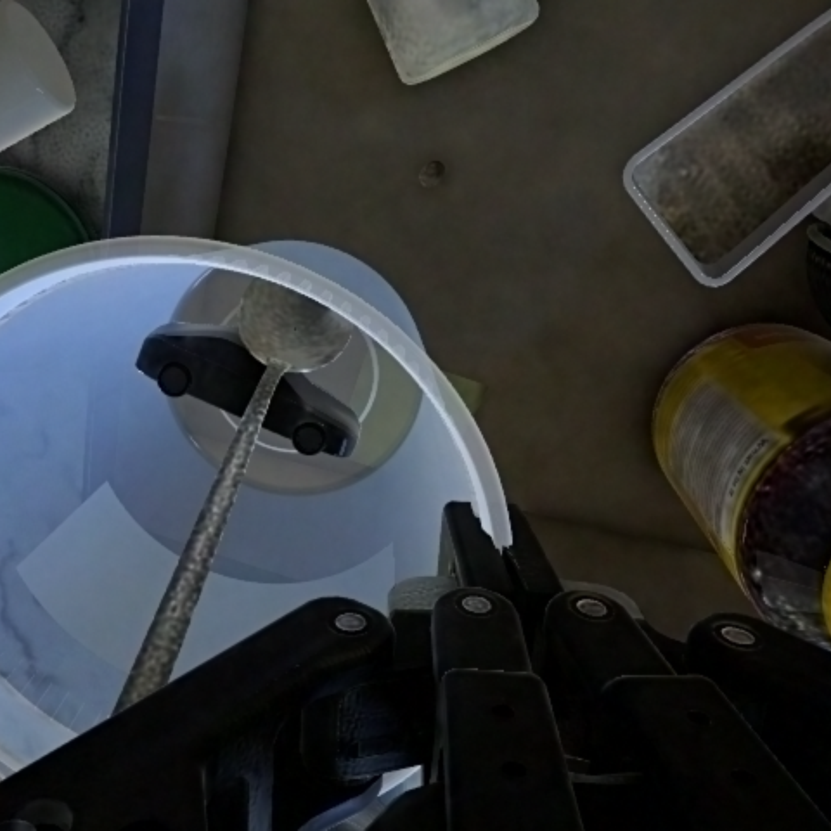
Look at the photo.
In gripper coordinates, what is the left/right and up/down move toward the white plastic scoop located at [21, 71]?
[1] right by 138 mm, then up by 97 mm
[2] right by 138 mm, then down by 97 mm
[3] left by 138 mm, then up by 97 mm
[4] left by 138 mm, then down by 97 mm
3
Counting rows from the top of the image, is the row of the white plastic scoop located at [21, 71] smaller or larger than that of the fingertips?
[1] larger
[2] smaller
2
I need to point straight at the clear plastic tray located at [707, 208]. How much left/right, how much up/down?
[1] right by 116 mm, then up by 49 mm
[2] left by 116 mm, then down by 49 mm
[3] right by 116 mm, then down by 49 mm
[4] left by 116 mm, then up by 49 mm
1
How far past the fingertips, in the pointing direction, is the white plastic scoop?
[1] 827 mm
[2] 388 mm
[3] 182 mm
3
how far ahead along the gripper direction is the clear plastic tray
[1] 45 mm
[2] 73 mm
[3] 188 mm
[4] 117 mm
3
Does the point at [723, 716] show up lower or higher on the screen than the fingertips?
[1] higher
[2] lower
2
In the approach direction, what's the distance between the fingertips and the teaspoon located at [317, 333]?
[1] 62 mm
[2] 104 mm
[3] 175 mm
2
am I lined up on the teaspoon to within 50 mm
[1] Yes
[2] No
1
